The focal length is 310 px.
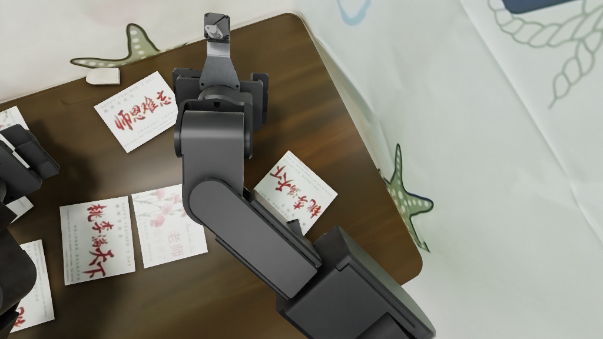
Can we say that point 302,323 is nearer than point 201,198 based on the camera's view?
No

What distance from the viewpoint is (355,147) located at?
0.549 metres

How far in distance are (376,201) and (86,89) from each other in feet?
1.640

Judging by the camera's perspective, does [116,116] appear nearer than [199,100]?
No

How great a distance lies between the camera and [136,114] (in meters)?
0.495

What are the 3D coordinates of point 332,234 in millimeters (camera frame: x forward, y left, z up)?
(374, -37, -78)

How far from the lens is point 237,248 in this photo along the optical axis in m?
0.303

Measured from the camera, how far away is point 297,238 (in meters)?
0.323

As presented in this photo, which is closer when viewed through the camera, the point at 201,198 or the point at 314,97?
the point at 201,198

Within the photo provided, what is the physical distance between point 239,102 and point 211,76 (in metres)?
0.056

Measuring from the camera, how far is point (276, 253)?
310mm

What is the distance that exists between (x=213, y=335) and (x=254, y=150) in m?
0.285

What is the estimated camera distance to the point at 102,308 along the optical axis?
0.439 metres

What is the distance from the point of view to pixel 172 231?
1.548ft

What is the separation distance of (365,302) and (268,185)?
0.812ft

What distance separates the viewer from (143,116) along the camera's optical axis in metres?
0.496

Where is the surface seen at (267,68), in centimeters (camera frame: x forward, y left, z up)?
(54.9, 5.9, 17.7)
